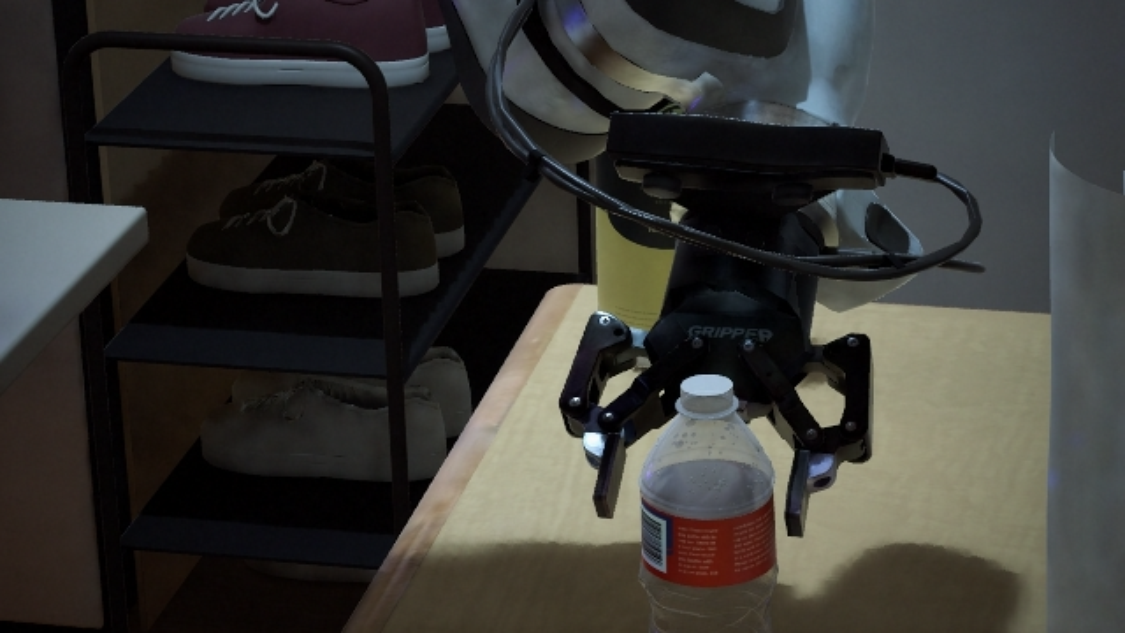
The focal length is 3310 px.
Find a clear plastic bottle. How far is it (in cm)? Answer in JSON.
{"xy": [725, 475], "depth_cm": 153.7}
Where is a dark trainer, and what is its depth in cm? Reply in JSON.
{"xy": [322, 255], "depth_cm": 320.8}
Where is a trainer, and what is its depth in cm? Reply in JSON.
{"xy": [334, 436], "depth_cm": 328.2}
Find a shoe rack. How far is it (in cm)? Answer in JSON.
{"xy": [447, 313], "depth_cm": 317.8}
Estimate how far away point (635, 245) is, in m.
2.029
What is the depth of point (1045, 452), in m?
1.938
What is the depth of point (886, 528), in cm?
185.3
